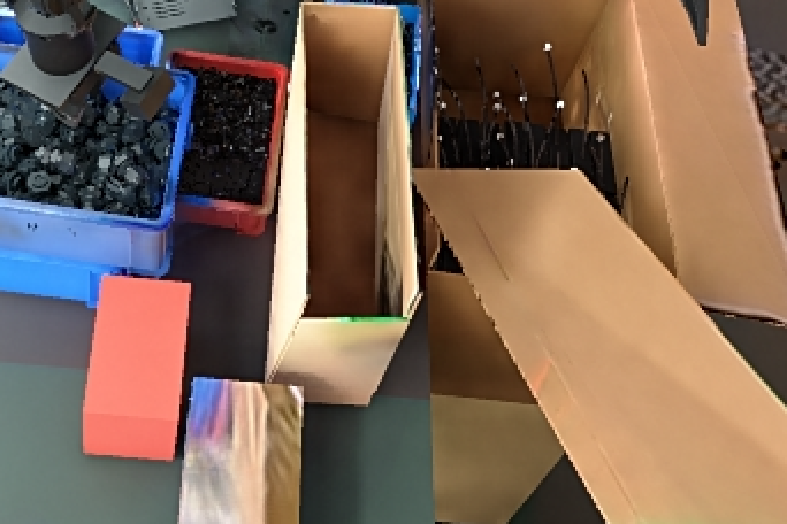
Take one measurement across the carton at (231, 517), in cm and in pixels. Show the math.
True span ≈ 9.7 cm
Endpoints: (179, 513), (298, 523)
Apparent span = √((298 - 179)² + (523 - 513)²) = 119 px
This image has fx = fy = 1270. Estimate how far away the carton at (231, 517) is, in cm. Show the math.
Depth = focal length × true span / apparent span = 1270 × 9.7 / 119 = 103.5 cm
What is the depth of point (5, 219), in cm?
112.9
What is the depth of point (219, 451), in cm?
105.7
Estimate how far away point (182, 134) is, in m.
1.162
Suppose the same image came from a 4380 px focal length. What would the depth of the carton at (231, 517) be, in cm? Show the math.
Depth = focal length × true span / apparent span = 4380 × 9.7 / 119 = 357.0 cm
